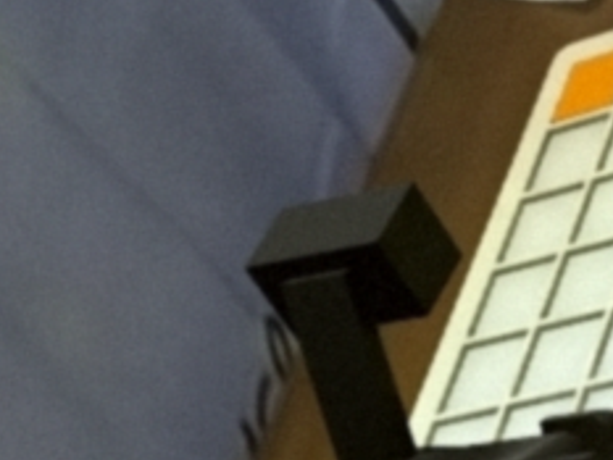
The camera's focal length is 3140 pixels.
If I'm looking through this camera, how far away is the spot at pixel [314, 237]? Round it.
about 30 inches
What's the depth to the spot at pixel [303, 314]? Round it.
about 30 inches
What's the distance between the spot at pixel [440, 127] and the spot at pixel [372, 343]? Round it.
about 13 inches
